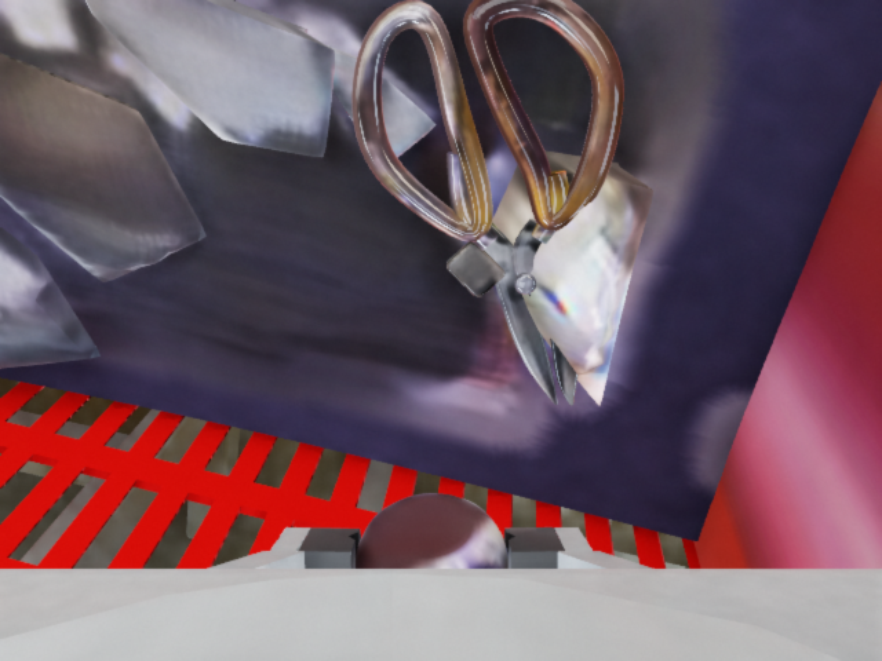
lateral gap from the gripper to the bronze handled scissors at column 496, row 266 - 2.7 centimeters to the right
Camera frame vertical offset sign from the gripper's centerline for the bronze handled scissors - up
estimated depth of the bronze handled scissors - 34.5 centimeters
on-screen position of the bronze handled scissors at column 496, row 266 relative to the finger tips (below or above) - above
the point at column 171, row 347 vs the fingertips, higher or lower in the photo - higher
